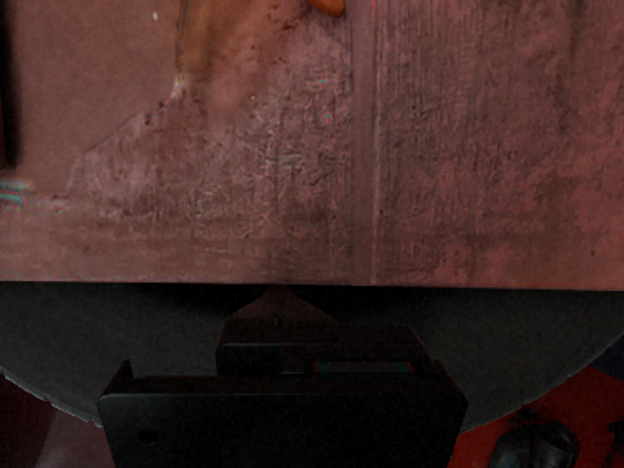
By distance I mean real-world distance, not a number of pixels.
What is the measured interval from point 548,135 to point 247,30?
0.165 metres

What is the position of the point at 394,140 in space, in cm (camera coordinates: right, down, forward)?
(4.1, -4.9, 16.4)

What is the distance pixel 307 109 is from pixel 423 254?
9.8 centimetres

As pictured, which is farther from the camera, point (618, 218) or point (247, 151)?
point (618, 218)

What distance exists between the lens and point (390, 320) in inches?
7.86

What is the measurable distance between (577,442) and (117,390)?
60.0 cm

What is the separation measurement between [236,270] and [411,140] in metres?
0.115

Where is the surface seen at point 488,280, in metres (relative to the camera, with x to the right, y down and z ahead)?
(0.094, 0.025, 0.178)

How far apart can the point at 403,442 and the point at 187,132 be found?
0.155m

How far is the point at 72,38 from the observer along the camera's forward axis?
135mm

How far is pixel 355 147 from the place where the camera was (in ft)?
0.528

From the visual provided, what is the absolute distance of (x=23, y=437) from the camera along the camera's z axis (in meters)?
0.355

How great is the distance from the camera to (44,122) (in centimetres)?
13.7

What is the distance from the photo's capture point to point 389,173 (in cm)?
16.5

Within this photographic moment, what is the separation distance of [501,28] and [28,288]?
29.3cm

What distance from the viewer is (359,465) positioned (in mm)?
75

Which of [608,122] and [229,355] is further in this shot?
[608,122]

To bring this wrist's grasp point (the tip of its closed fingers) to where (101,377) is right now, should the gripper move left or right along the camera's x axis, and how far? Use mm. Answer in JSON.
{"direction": "left", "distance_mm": 102}

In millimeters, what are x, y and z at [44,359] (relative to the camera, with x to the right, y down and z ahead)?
(-155, 73, 154)

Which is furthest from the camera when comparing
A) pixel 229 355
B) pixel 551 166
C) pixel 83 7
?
pixel 551 166

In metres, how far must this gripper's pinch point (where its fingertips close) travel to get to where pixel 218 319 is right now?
0.043

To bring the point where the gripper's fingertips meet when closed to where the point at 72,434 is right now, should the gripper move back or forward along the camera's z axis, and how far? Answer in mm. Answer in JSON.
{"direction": "forward", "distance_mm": 182}

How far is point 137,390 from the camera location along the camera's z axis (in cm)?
7.5

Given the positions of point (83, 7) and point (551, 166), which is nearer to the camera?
point (83, 7)

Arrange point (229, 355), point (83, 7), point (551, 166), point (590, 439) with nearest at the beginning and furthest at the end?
point (229, 355) → point (83, 7) → point (551, 166) → point (590, 439)

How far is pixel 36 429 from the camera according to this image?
0.357m

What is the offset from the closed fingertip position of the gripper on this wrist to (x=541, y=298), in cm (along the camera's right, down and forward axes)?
(15.9, 0.3, 2.0)
